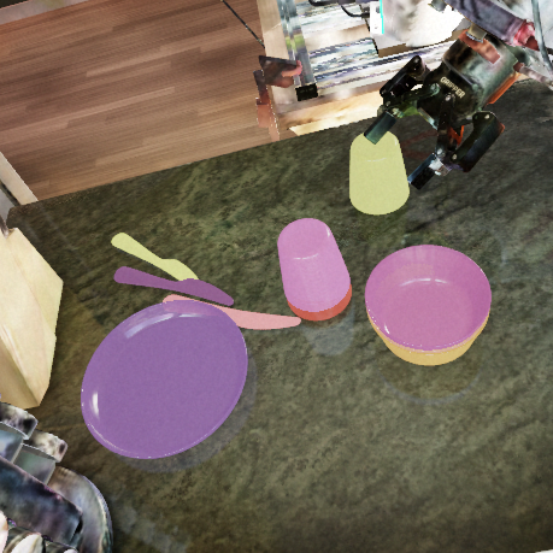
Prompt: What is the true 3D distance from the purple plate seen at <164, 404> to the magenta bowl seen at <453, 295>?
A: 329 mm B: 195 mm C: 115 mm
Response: A

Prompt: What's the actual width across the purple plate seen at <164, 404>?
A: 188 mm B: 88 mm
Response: A

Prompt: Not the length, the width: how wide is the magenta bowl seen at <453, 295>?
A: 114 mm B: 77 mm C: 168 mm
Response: A

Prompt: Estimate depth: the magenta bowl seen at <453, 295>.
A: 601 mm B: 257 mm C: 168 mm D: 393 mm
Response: A

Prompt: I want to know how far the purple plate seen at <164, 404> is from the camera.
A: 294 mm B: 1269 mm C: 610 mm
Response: C

